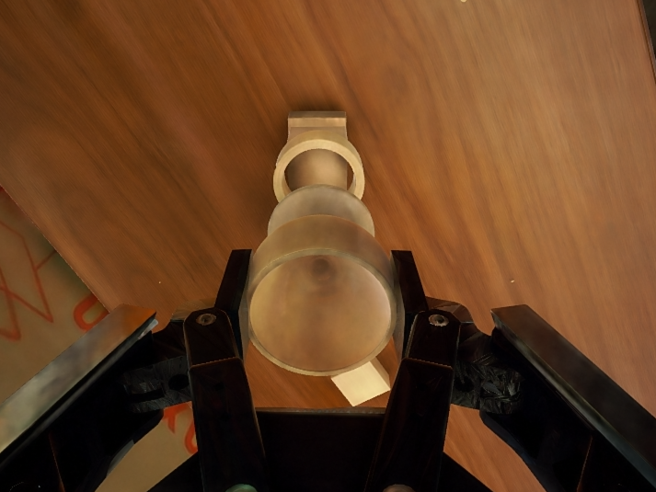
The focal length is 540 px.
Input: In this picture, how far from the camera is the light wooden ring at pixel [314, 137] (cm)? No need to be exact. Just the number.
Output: 23
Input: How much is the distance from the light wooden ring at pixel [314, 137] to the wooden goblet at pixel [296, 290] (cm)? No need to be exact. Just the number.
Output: 8
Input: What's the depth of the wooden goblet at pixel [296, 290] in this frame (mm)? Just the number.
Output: 185
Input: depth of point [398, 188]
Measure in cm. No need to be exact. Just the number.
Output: 30
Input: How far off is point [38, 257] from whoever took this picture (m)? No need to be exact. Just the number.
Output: 0.32
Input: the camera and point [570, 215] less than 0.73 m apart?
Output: yes
